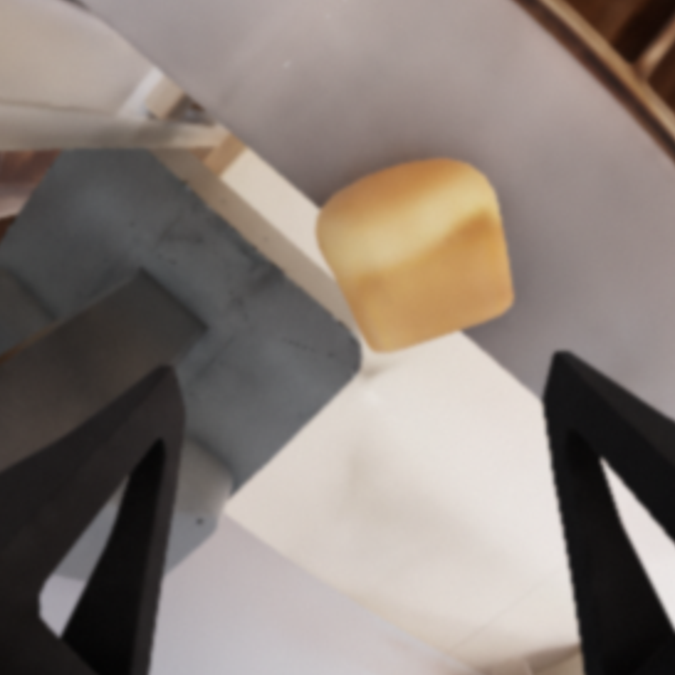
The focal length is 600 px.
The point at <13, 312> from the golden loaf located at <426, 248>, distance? approximately 0.713 m
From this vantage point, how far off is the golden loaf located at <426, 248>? approximately 0.167 m
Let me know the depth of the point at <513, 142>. approximately 0.198 m
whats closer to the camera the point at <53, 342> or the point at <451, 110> the point at <451, 110>
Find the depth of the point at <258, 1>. approximately 0.185 m
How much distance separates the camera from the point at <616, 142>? approximately 0.197 m
